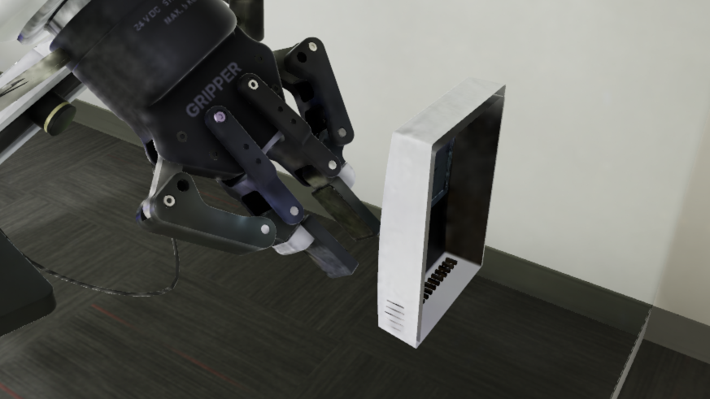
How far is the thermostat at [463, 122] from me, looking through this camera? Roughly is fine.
0.3 m
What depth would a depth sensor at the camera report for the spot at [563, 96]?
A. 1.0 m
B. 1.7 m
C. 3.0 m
B
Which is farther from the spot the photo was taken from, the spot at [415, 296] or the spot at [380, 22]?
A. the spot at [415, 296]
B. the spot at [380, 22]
B
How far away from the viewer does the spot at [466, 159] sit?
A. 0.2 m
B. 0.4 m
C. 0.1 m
B
